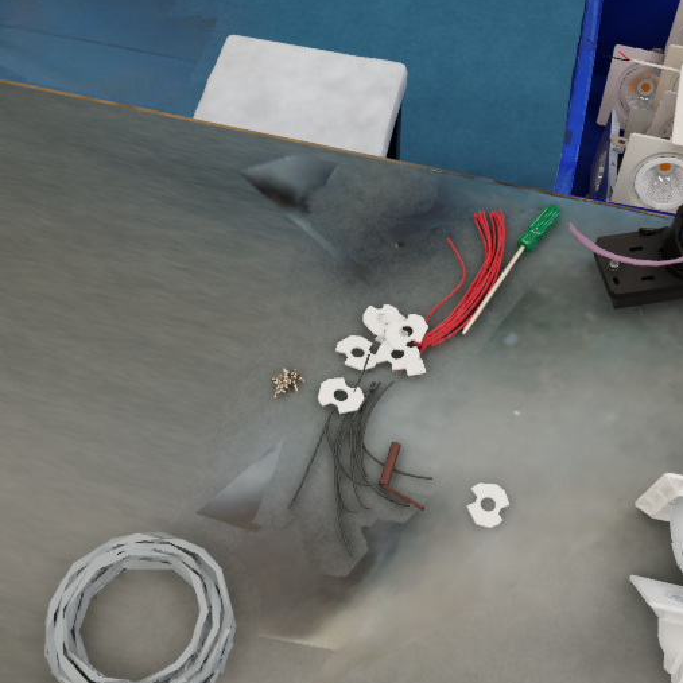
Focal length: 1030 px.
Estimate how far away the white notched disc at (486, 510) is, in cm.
105.3
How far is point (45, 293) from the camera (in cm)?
112.5
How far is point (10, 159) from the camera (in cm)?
122.1
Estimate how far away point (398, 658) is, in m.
0.937
